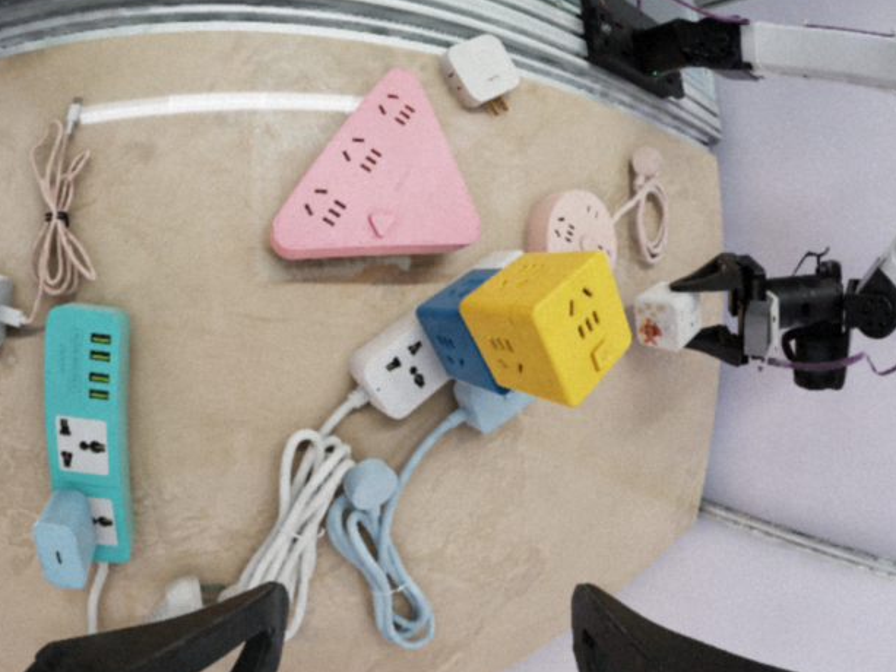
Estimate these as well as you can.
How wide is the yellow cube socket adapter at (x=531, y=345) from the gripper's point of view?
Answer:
Looks like 0.081 m.
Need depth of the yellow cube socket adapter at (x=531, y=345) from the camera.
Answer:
It's 0.193 m away.
